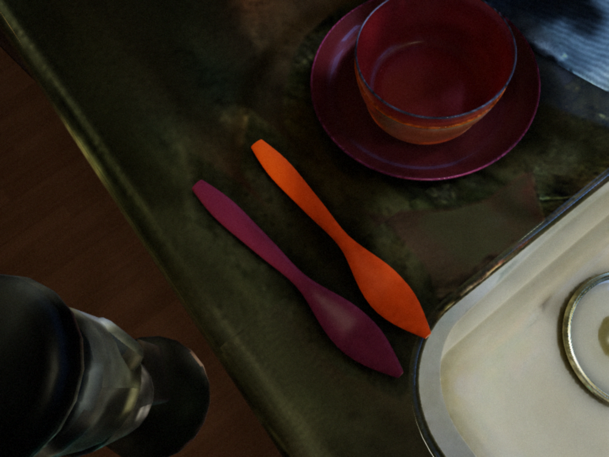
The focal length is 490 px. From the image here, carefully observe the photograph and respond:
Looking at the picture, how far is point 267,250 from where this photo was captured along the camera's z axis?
37.8 cm

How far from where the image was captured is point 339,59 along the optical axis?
441 mm

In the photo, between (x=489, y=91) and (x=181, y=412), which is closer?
(x=181, y=412)

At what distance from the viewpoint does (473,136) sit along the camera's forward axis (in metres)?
0.406

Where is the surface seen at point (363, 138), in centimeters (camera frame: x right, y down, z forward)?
(5.1, -7.6, 41.5)

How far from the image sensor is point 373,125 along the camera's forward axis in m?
0.418

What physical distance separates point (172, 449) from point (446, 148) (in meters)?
0.315

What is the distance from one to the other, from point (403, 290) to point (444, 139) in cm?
12.7

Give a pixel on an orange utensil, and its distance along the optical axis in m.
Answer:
(381, 277), 0.369 m

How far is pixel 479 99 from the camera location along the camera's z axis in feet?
1.312

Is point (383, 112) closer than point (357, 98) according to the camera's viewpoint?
Yes

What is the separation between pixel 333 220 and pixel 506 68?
0.578 ft

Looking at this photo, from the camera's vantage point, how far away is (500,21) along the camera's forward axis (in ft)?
1.224

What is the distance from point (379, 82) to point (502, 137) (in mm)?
112

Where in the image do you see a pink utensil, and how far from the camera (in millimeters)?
(346, 322), 360 millimeters

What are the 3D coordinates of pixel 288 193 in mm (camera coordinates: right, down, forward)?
(-13, -29, 396)

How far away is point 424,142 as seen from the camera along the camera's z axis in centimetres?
39.5

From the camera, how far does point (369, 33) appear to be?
0.393 metres

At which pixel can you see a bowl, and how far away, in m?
[439, 134], 0.371 m

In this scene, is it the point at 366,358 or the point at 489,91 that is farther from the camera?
the point at 489,91
